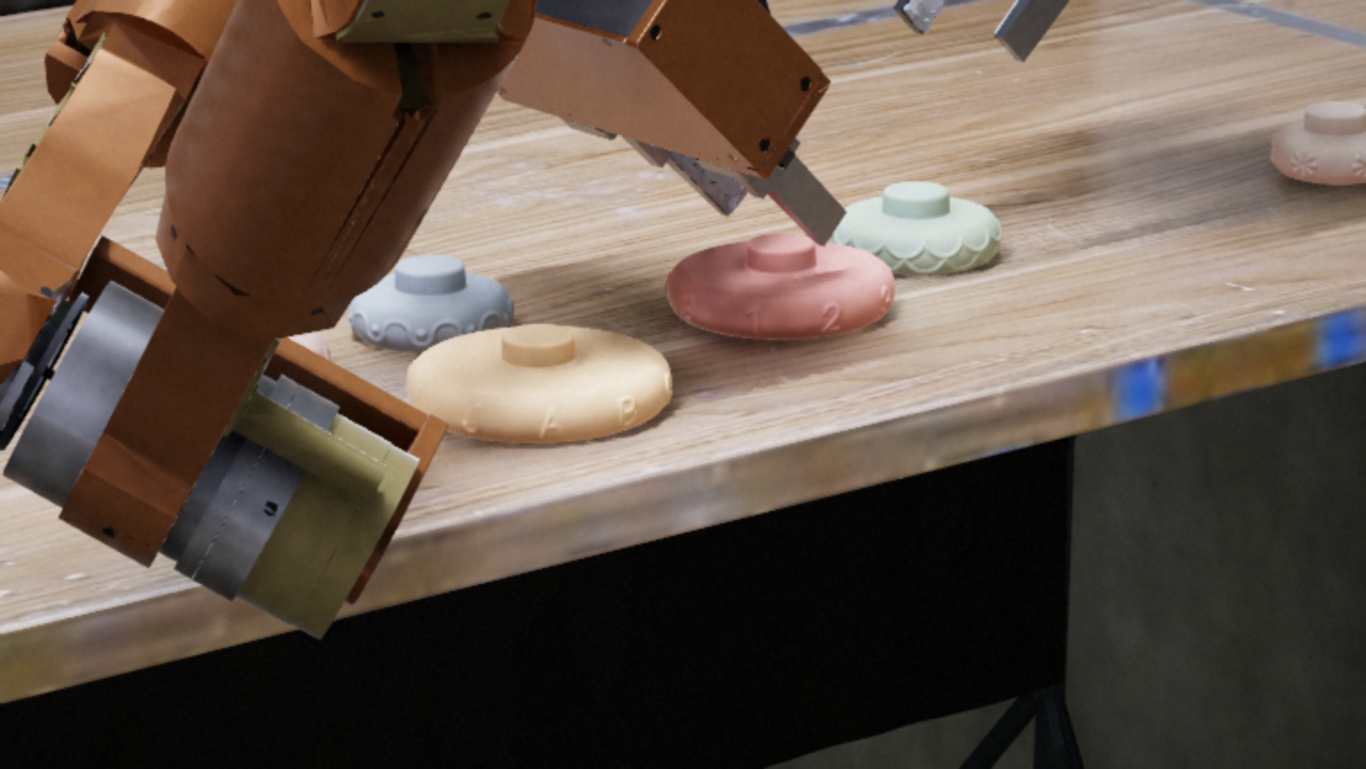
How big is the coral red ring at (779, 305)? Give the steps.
Actual size ~ 8.6 cm
Edge pixels: (665, 286), (894, 286)
Size in pixels = 894 - 665 = 229 px
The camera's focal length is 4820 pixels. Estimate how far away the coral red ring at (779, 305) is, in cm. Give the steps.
Distance = focal length * actual size / size in pixels = 4820 * 8.6 / 229 = 181.0 cm
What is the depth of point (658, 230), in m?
1.923
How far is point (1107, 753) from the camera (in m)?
2.850
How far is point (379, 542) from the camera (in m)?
1.363
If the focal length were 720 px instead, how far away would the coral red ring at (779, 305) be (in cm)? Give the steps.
Distance = focal length * actual size / size in pixels = 720 * 8.6 / 229 = 27.0 cm
